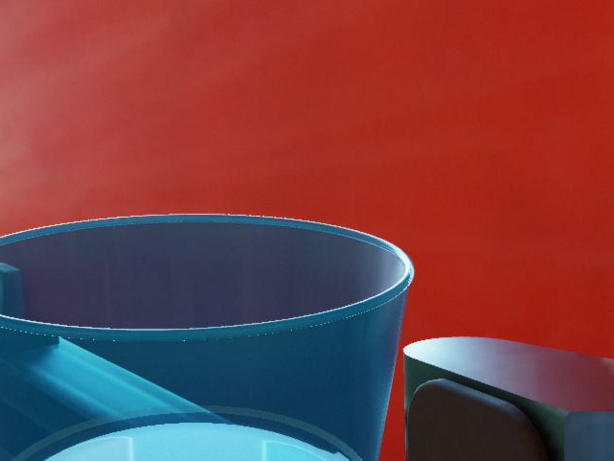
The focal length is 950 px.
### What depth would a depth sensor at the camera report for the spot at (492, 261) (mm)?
Around 422 mm.

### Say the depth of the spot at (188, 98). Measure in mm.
Maybe 578 mm.

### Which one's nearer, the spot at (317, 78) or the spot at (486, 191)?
It's the spot at (486, 191).

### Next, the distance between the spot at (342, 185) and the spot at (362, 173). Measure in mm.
Around 16 mm.

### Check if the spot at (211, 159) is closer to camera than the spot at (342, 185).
No.

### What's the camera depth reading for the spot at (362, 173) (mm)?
About 475 mm.

